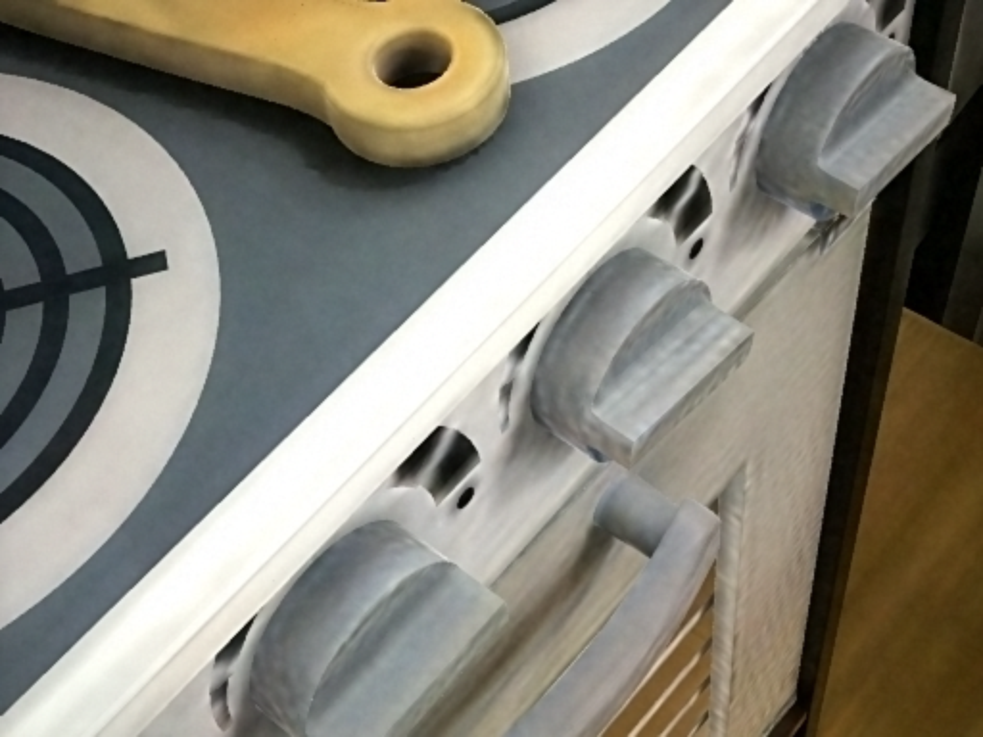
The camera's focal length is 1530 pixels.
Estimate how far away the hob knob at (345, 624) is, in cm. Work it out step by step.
Real span ≈ 3.1 cm
Opposite edges: (295, 580), (435, 702)
Span in pixels = sqrt((435 - 295)^2 + (702 - 580)^2) = 186 px
Distance = focal length * real span / span in pixels = 1530 * 3.1 / 186 = 25.5 cm
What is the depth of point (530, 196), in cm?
23.1
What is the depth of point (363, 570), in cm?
24.2
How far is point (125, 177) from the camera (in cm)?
24.2
